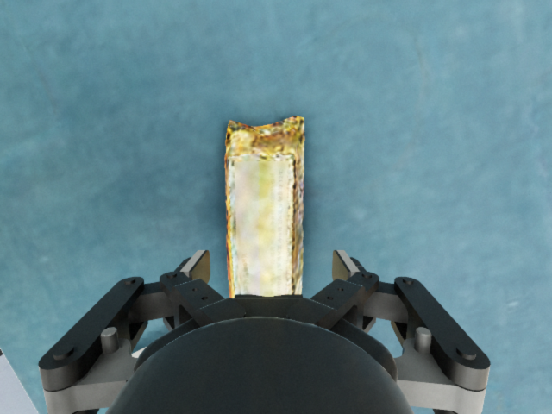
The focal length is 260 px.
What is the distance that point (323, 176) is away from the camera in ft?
0.728

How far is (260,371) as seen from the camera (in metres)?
0.042

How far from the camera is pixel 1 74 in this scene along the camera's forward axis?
20.5cm

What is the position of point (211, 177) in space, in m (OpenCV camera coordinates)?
(-0.055, -0.026, 0.221)

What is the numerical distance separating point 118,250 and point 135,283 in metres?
0.131

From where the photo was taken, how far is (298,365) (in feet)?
0.144

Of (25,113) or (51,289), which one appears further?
(51,289)

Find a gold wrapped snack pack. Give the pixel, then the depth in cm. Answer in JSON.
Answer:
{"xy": [253, 257], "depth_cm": 20.3}

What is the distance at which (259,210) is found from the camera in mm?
197

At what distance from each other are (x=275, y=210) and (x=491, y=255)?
0.206 metres

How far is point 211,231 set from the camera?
0.754ft

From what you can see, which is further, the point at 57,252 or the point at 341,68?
the point at 57,252

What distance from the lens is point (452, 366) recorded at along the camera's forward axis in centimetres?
7.8

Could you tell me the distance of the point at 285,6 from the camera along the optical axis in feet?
0.649

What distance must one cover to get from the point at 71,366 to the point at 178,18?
0.751 feet

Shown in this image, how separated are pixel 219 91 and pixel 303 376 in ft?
0.696

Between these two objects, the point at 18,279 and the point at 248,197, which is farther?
the point at 18,279

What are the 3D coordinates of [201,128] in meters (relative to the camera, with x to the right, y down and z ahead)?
(-0.062, -0.066, 0.214)
